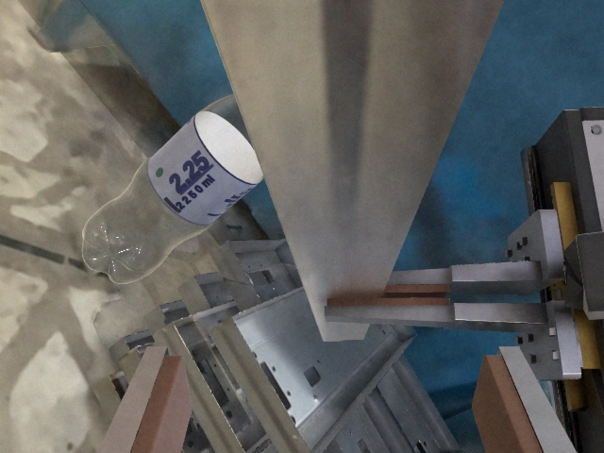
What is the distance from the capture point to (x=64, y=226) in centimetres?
66.0

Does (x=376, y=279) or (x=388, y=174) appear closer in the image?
(x=388, y=174)

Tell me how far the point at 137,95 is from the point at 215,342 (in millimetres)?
717

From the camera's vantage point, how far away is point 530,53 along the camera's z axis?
2.153ft

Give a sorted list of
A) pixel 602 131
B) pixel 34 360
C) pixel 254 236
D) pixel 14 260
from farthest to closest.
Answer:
pixel 254 236 > pixel 14 260 > pixel 34 360 > pixel 602 131

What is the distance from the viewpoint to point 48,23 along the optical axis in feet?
2.751

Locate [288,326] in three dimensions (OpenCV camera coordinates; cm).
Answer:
(-1.4, 10.7, 53.6)

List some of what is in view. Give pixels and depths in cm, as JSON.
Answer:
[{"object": "plastic water bottle", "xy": [193, 160], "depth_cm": 54.7}, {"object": "steel channel", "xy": [295, 338], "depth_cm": 53.2}]

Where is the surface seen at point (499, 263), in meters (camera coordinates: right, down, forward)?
(0.073, 0.014, 0.183)

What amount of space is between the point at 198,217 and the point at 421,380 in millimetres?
489

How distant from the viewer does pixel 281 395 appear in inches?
21.86

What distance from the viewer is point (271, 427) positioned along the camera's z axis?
0.414 meters

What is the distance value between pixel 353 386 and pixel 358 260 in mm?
461

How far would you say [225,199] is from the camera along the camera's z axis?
0.577m

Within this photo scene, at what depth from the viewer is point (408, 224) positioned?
110 mm

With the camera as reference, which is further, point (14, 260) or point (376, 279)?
point (14, 260)

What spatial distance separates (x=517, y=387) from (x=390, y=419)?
1.834ft

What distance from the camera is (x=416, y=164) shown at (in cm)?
8.1
